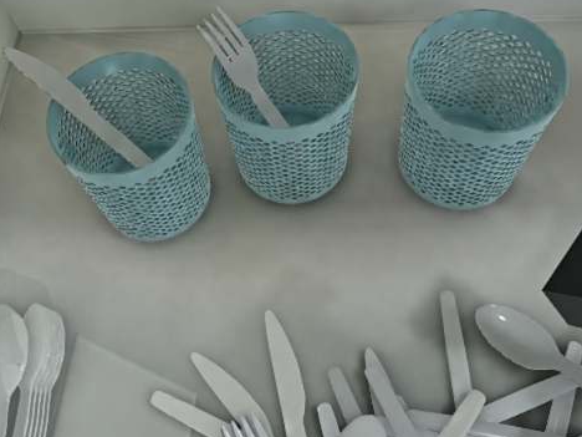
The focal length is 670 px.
Prompt: please estimate depth for the blue cup at 260,161
Use cm. Format: JSON
Response: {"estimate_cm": 43.5}

Prompt: Tell me the distance between the camera and the spot at 576,75. Use cm. Format: JSON
Response: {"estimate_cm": 52.8}

Prompt: Determine whether the spot at 433,367 or the spot at 558,32 is closer to the camera. Format: JSON
Response: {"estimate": "spot at 433,367"}

Prompt: Range to the spot at 516,217? Use cm. Format: JSON
Response: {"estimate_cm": 48.1}

Prompt: Please determine how far apart the spot at 516,217 and the blue cup at 260,161 are. Use cm. Format: JSON
Response: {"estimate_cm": 18.5}

Prompt: How far from the spot at 510,396 is the spot at 490,404? Use cm. Format: JSON
Response: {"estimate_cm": 1.3}

